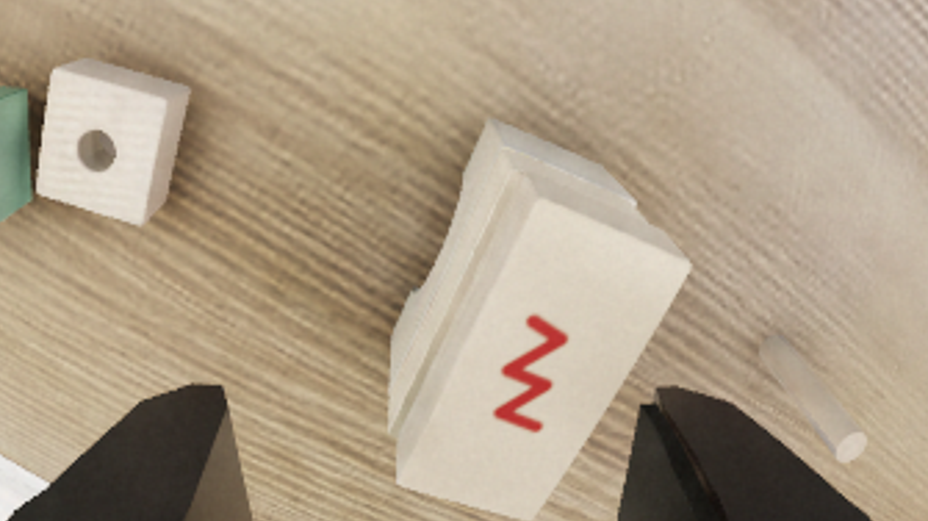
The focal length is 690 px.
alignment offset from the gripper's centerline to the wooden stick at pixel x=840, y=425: 9.6 centimetres to the right; 3.3 centimetres down.
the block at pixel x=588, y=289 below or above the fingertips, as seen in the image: Above.
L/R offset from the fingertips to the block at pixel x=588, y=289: 2.4 centimetres to the right.
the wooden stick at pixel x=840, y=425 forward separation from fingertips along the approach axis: 4.4 centimetres.
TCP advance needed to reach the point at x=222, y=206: 8.4 centimetres.
